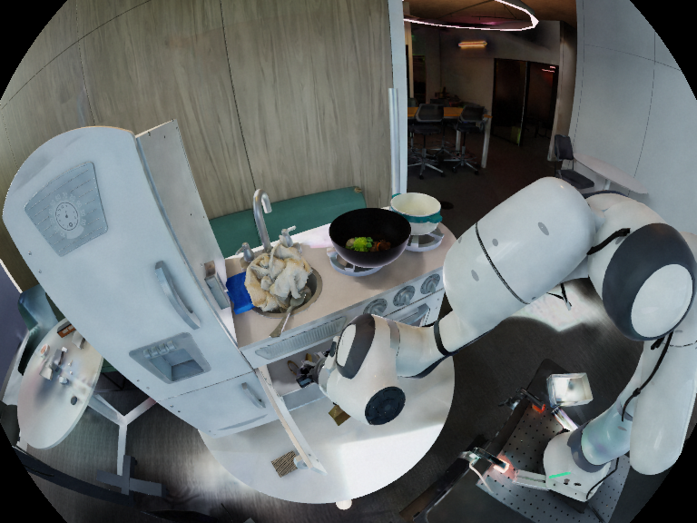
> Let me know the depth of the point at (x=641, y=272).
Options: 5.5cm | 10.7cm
10.7cm
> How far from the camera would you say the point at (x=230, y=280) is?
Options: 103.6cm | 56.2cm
56.2cm
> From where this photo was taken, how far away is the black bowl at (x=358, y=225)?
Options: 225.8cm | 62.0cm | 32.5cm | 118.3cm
62.0cm
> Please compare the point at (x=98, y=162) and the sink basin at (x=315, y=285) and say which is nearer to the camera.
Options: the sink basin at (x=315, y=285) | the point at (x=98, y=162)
the point at (x=98, y=162)
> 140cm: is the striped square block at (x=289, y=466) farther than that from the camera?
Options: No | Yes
No
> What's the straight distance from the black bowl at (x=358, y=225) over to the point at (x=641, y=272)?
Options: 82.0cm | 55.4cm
55.4cm
